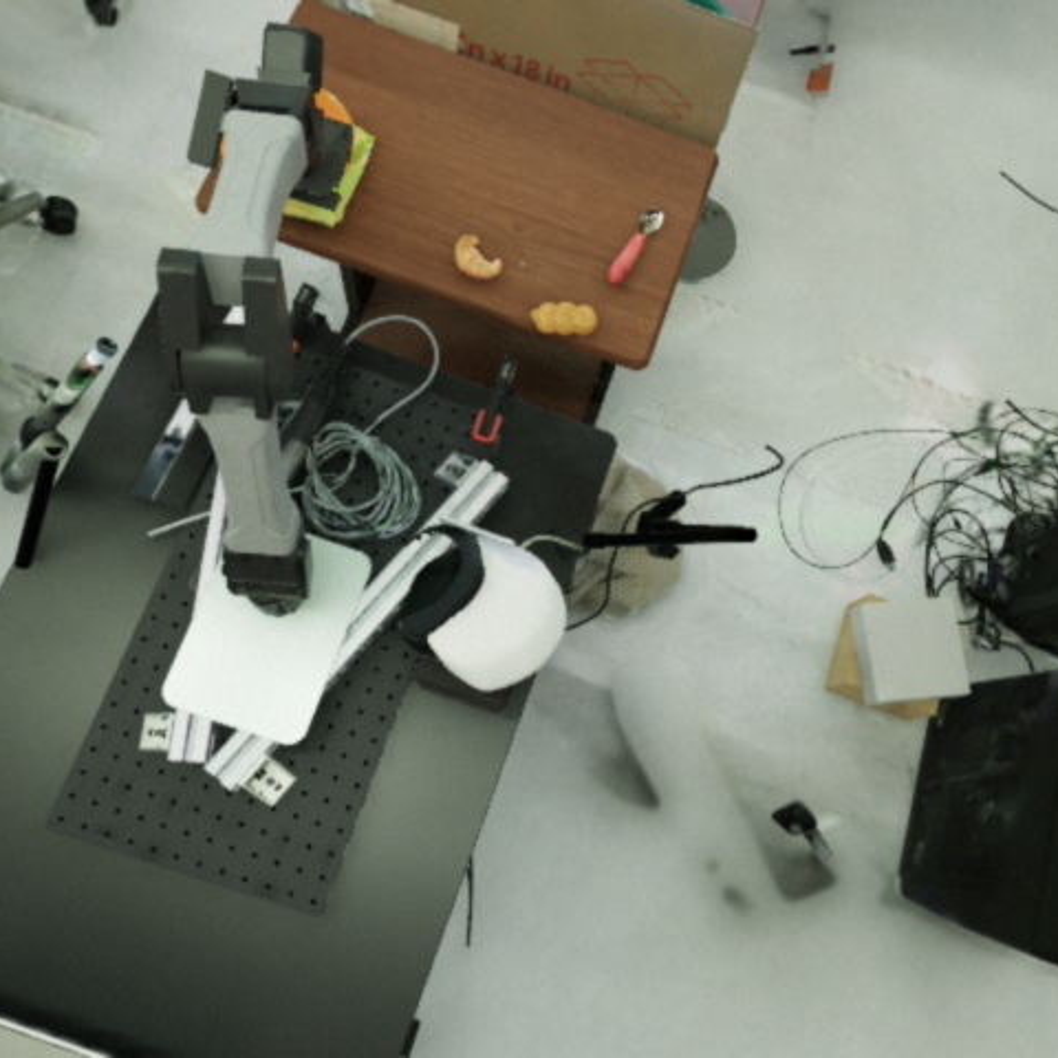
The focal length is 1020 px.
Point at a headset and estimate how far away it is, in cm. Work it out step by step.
Position in the image: (505, 587)
Endpoints: (444, 696), (503, 538)
Size in pixels = sqrt((503 - 444)**2 + (696 - 538)**2) = 169 px
Real size ~ 18.8 cm
Depth = focal length * real size / size in pixels = 1020 * 18.8 / 169 = 113.5 cm
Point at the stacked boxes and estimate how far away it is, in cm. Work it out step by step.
Position in the image: (913, 640)
Endpoints: (833, 653), (965, 661)
Size in pixels = sqrt((965 - 833)**2 + (661 - 653)**2) = 132 px
Real size ~ 24.5 cm
Depth = focal length * real size / size in pixels = 1020 * 24.5 / 132 = 189.3 cm
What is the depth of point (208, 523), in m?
1.185
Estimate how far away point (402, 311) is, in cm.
202.6
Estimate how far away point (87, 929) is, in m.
1.068
